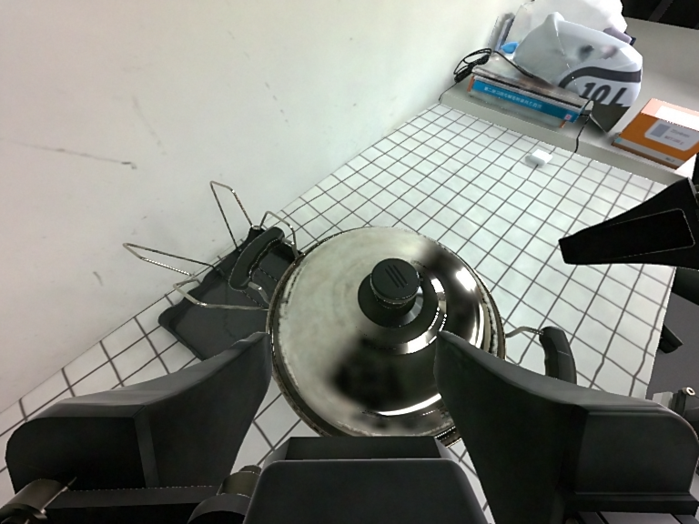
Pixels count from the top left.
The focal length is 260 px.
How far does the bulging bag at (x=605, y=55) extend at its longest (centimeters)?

around 28.0cm

